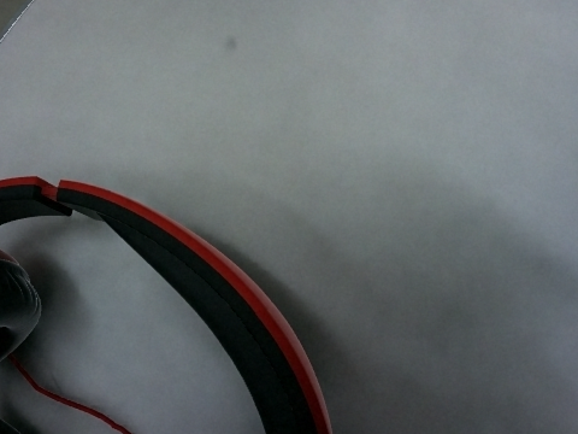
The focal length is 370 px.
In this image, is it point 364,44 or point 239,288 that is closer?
point 239,288

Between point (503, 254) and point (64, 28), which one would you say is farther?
point (64, 28)

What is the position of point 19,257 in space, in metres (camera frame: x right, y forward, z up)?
(-0.130, 0.146, -0.021)

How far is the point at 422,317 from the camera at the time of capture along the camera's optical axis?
0.125 metres

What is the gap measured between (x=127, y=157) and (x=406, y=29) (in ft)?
0.438

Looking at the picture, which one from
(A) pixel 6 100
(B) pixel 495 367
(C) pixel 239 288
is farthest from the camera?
(A) pixel 6 100

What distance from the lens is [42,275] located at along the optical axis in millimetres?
144

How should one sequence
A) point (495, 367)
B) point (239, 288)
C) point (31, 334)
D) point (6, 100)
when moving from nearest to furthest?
point (239, 288), point (495, 367), point (31, 334), point (6, 100)

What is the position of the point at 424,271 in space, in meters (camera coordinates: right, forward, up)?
(0.049, 0.128, -0.020)

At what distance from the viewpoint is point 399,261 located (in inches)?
5.08

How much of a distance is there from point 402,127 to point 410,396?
0.335 feet

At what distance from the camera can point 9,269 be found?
0.354 ft

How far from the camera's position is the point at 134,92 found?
15.1 cm

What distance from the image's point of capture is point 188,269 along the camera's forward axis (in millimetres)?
89

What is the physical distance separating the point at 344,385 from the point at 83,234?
0.123 m

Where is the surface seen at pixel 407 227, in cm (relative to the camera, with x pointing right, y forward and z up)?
(4.3, 13.1, -0.4)

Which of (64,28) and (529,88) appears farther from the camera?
(64,28)

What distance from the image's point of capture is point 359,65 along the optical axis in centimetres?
14.2

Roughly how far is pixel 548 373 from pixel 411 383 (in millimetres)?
60

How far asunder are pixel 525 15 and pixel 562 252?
4.55 inches

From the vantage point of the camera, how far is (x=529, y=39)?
0.136 meters

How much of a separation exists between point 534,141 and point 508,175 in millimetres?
21

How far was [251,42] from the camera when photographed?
0.149 meters
